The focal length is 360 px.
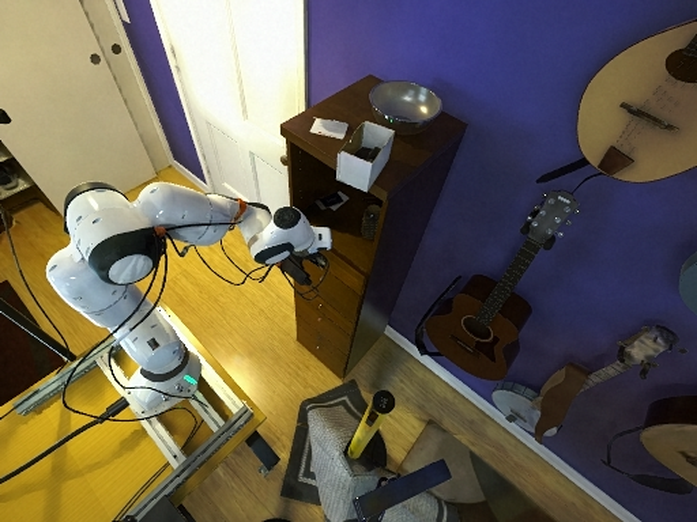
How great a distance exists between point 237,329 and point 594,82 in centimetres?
202.9

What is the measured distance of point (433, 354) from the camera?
177.6 cm

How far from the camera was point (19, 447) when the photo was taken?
103.9 cm

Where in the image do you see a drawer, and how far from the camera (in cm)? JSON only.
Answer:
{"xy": [306, 341], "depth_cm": 204.9}

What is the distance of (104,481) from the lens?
1012 millimetres

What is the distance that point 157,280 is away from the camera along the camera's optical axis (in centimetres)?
234.8

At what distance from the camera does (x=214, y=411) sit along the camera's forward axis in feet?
3.637

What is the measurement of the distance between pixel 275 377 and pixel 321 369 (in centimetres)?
26.5

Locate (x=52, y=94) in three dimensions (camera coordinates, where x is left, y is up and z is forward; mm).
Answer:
(1671, 941, 2047)

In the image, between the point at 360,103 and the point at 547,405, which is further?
the point at 547,405

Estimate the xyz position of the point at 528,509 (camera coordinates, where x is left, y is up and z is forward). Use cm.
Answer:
(-88.6, -122.0, 178.1)

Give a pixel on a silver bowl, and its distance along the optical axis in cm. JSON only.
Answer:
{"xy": [387, 101], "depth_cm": 104.7}

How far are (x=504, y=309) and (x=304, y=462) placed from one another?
1250mm

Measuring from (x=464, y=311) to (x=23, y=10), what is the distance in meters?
2.500

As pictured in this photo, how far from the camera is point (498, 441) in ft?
6.420

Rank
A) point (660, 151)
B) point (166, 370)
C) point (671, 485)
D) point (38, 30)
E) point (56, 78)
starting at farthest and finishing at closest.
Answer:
point (56, 78) > point (38, 30) > point (671, 485) > point (166, 370) > point (660, 151)

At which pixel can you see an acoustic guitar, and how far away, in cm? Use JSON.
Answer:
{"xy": [483, 351], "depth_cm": 144.9}

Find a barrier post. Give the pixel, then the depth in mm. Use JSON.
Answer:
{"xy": [369, 434], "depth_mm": 1264}

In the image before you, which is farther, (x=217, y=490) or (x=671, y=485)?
(x=217, y=490)

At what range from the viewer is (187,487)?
3.356 ft

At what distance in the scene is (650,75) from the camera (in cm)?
67.3
